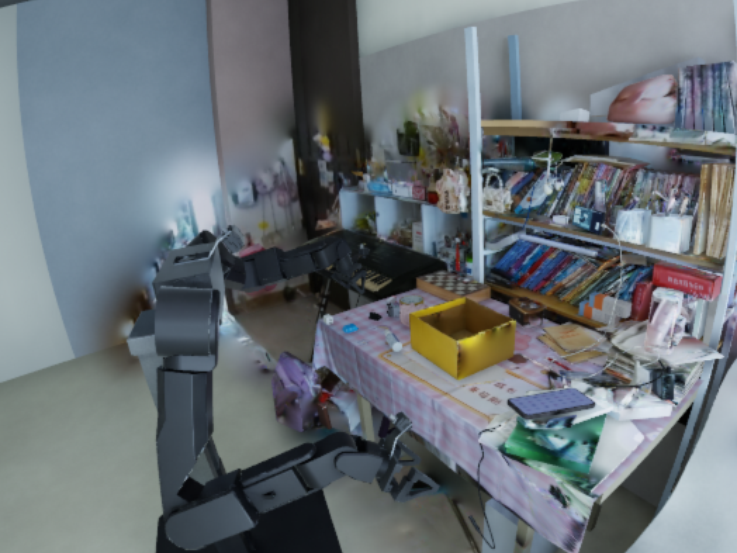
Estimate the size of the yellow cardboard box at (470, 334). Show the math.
Actual size ≈ 30.4 cm
Opposite edges: (416, 351), (516, 321)
Size in the image = √((516 - 416)² + (351 - 321)²) = 104 px
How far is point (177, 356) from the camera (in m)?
0.668
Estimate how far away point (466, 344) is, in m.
1.163
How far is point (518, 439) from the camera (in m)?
0.901
